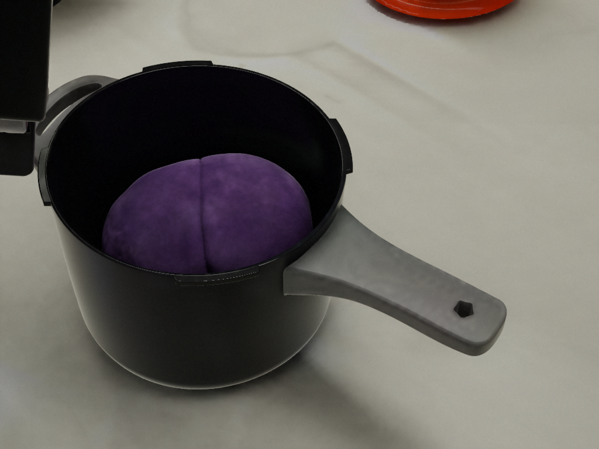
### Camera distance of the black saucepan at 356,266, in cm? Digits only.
38.1

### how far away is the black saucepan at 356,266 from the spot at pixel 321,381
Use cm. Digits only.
7.3

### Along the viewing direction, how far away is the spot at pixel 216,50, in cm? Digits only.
59.8

